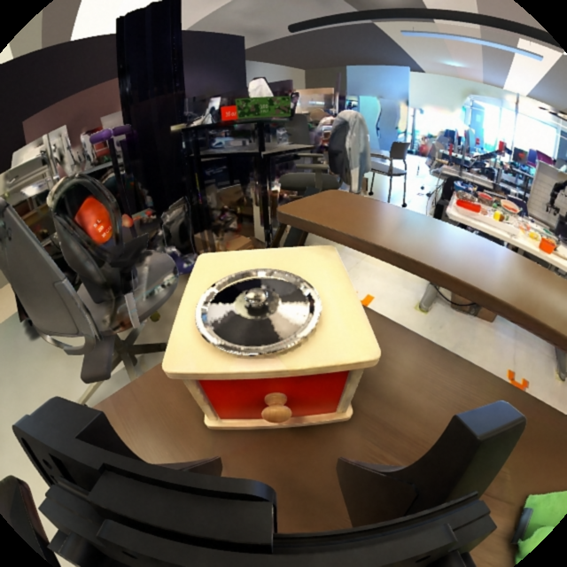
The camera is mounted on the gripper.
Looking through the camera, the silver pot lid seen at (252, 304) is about 18.8 centimetres away.
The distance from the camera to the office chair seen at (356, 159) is 143.9 centimetres.
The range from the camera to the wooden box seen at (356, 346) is 16.1 centimetres.
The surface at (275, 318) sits 18.0 centimetres from the camera.
